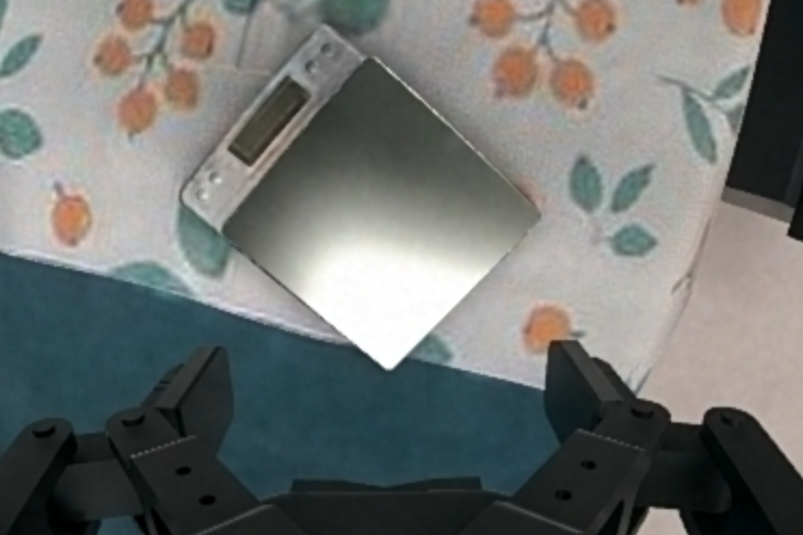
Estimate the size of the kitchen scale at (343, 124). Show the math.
Real size ≈ 12.4 cm
Opposite edges: (247, 104), (469, 294)
Size in pixels = √((469 - 247)² + (294 - 104)²) = 292 px
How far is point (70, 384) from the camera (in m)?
0.278
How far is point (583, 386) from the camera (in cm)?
12.0
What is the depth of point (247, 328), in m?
0.268
